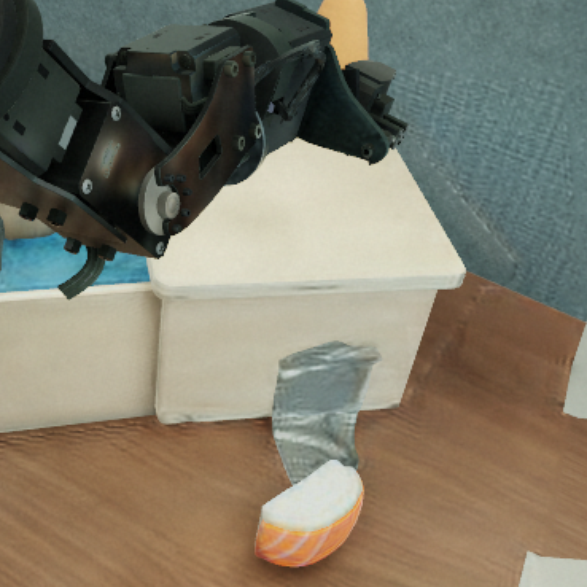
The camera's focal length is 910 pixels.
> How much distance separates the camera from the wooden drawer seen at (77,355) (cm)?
42.3 centimeters
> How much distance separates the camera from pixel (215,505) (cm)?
43.0 centimeters
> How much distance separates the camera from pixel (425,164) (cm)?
59.5 centimeters
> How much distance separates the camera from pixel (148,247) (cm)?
26.8 centimeters
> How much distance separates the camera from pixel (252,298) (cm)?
41.9 centimeters
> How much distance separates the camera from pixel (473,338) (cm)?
55.5 centimeters
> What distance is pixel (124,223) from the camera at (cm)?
25.6 centimeters
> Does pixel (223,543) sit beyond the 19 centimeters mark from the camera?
yes
